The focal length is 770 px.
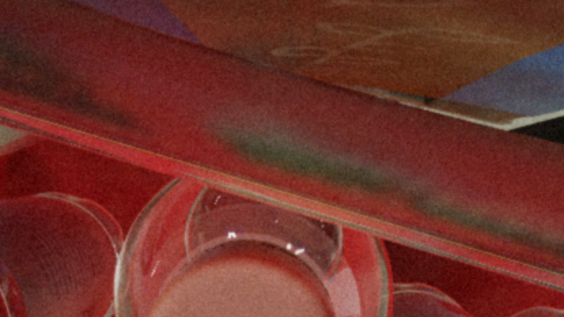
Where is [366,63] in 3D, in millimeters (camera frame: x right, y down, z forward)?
(37, -42, 341)

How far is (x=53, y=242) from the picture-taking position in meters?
0.224

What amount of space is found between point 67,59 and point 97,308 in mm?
239

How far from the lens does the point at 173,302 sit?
0.107 m

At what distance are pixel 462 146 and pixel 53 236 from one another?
22.1 cm

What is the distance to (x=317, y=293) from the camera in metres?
0.108

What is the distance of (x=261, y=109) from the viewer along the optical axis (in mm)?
26

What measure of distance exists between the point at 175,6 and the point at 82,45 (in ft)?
0.518

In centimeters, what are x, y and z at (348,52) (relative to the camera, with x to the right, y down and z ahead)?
(2.7, -4.4, 31.4)

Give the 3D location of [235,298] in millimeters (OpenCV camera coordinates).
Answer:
(-6, 20, 107)

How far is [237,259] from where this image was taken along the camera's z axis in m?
0.108

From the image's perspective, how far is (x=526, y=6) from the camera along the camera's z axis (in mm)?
187

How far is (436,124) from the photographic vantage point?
0.019 meters

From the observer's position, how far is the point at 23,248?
20.0 centimetres

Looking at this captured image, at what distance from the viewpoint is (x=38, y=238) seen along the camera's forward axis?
0.215 meters

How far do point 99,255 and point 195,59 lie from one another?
25.3 cm
